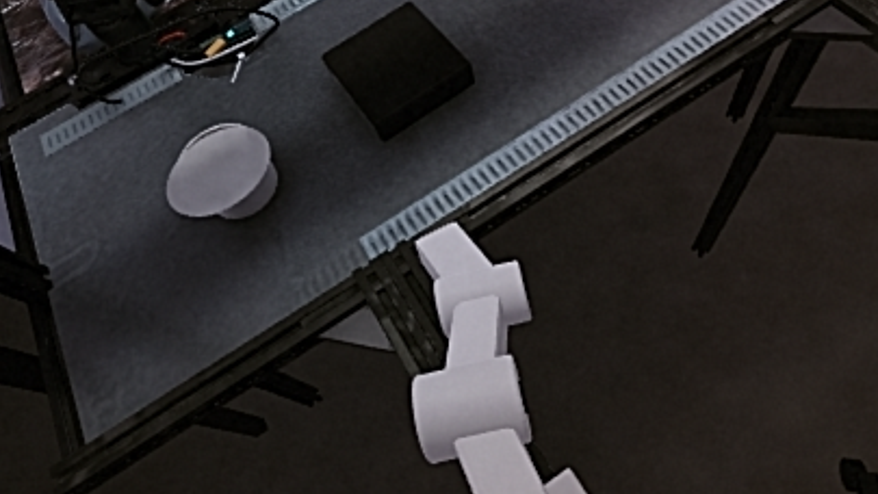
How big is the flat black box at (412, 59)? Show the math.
Actual size ≈ 12.6 cm
Edge pixels: (351, 100), (446, 37)
Size in pixels = sqrt((446 - 351)^2 + (100 - 37)^2) = 114 px
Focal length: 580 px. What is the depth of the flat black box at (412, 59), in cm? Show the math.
Depth = focal length * actual size / size in pixels = 580 * 12.6 / 114 = 64.1 cm
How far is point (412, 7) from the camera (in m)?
0.671
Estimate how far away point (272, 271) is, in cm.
58.7
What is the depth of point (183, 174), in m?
0.587
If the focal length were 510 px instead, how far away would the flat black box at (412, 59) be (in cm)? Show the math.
Depth = focal length * actual size / size in pixels = 510 * 12.6 / 114 = 56.4 cm
